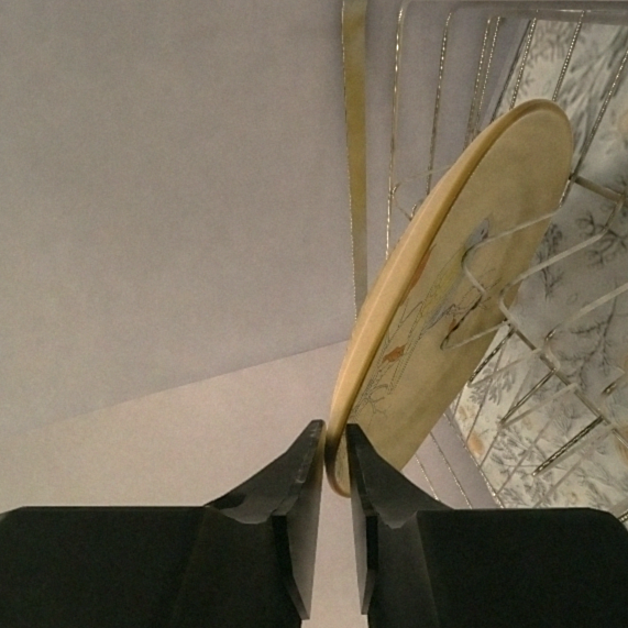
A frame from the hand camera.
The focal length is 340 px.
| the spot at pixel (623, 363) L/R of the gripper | Right. |
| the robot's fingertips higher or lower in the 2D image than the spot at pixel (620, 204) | Lower. |
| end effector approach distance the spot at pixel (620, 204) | 7.7 centimeters. |
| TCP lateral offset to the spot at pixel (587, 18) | Right by 11.2 centimeters. |
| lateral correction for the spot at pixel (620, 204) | Right by 13.1 centimeters. |
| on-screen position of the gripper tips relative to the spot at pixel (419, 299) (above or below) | Below. |
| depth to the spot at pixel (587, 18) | 15.1 centimeters. |
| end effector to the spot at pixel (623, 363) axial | 6.2 centimeters. |
